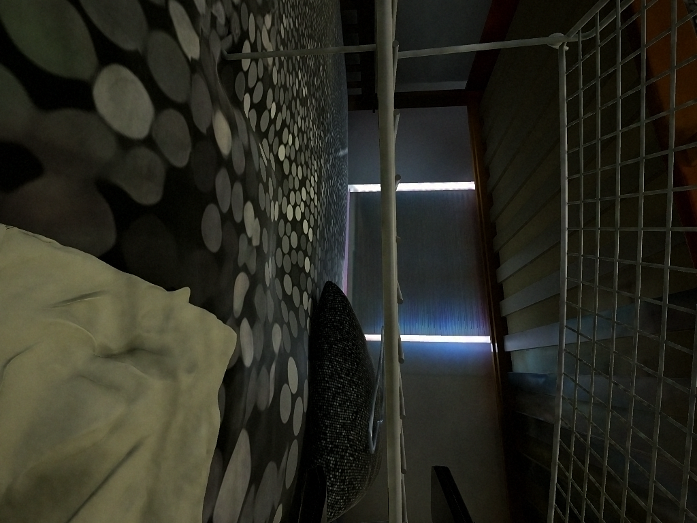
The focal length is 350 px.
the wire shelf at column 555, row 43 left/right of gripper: right
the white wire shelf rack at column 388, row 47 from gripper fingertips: 18 centimeters
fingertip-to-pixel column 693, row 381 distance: 23 centimeters
